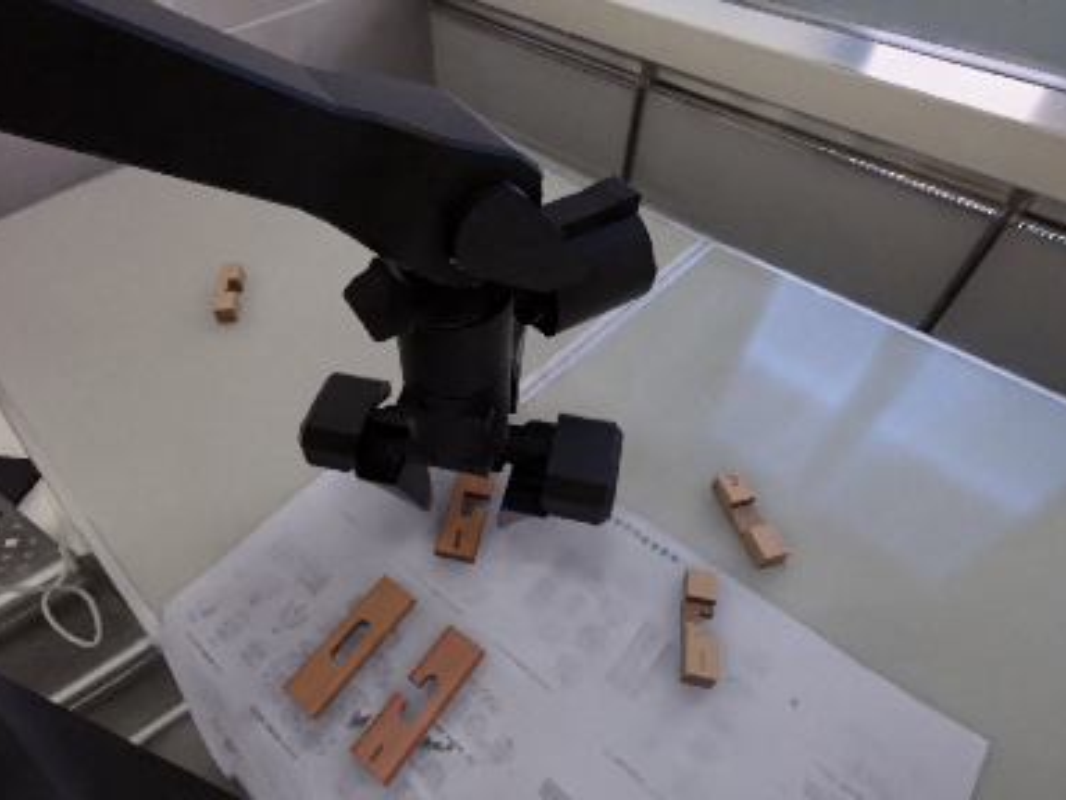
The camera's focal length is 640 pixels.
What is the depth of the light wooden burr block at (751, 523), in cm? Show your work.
True span ≈ 6.9 cm
Edge pixels: (722, 474), (777, 566)
Span in pixels = √((777 − 722)² + (566 − 474)²) = 107 px
Distance = focal length × true span ÷ span in pixels = 640 × 6.9 ÷ 107 = 41.3 cm
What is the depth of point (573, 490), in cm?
34.3
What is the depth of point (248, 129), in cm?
18.0
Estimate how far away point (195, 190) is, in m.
0.743
